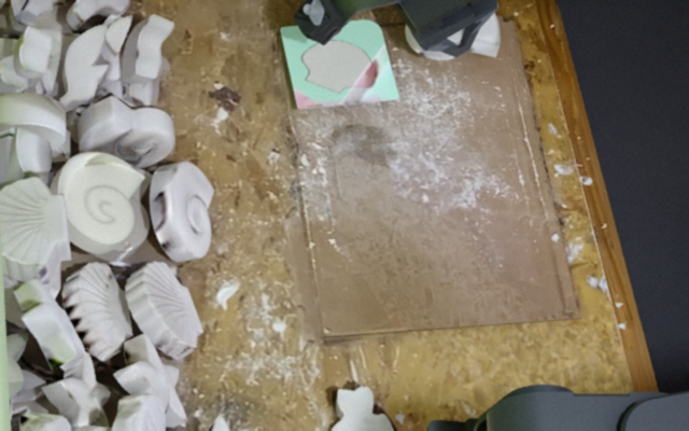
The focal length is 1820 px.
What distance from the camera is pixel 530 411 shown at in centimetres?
94.4

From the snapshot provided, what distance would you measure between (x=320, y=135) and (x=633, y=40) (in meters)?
0.353

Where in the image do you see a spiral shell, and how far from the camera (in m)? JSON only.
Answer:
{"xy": [191, 233], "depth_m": 1.338}

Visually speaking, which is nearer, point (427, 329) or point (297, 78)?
point (427, 329)

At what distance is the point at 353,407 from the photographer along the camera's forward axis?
1.287 m

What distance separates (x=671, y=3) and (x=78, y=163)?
61.8cm

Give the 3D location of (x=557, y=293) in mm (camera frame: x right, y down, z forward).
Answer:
(161, 59, 1378)

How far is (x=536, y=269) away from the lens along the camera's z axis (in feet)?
4.552

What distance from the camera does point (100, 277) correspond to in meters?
1.307

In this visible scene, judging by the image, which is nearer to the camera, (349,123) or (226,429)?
(226,429)

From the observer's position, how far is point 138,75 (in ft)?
4.596

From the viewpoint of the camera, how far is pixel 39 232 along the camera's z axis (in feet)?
4.108

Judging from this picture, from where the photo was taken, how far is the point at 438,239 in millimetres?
1394

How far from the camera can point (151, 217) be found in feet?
4.361

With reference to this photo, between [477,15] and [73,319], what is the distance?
380 millimetres

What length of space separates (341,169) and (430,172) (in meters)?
0.070

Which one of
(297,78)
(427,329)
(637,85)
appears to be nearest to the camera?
(427,329)

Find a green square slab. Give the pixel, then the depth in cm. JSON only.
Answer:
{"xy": [295, 51], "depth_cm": 145.4}

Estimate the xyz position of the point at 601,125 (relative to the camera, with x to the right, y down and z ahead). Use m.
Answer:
(0.223, -0.078, 1.575)
